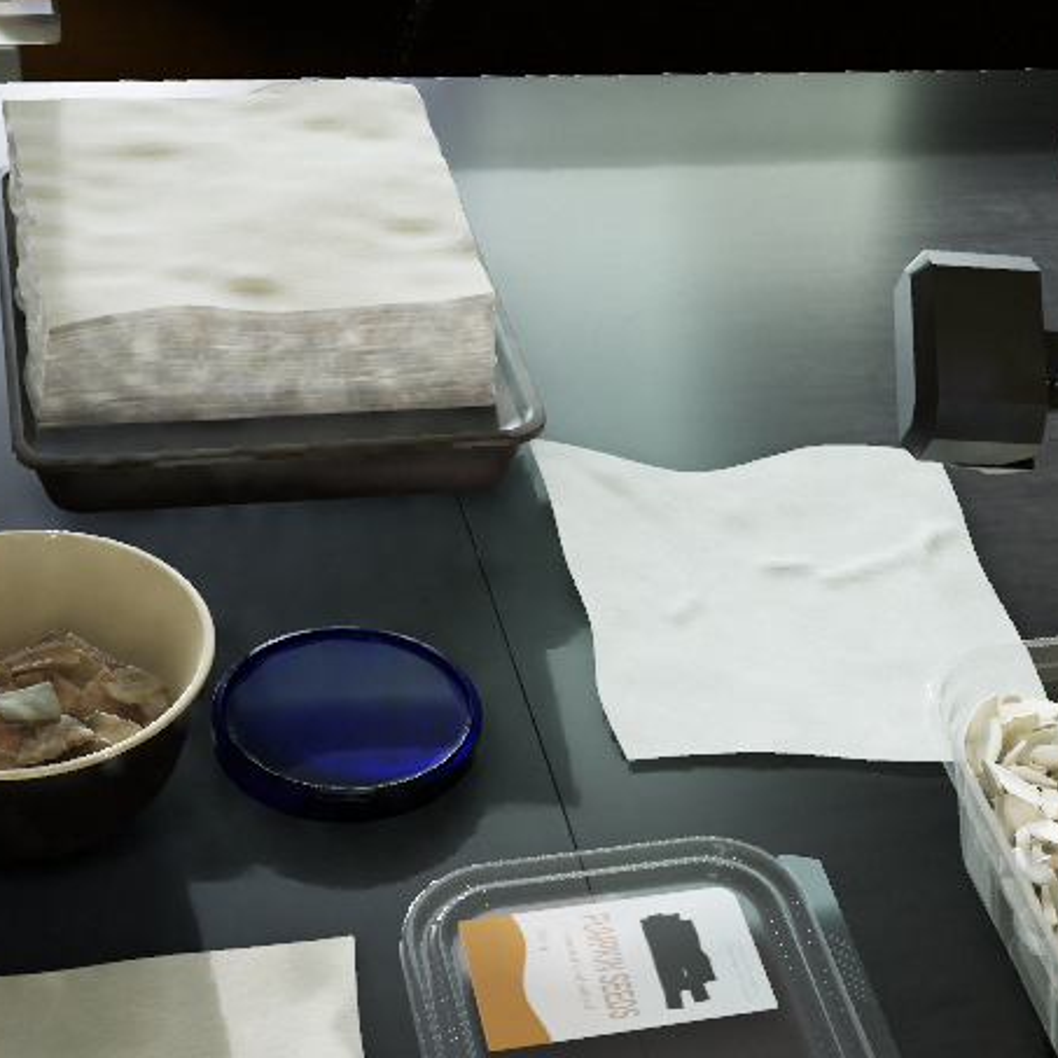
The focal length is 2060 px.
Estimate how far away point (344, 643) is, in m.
0.724
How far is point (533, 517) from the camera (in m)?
0.814
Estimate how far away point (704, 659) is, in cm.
75.5
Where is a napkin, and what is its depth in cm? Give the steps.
Position in the image: (725, 601)
Opposite edges: (581, 599), (1001, 602)
Apparent span = √((1001 − 581)² + (602 − 599)²) = 420 px
Actual span ≈ 16.5 cm
Depth = focal length × actual span / apparent span = 2060 × 16.5 / 420 = 80.9 cm
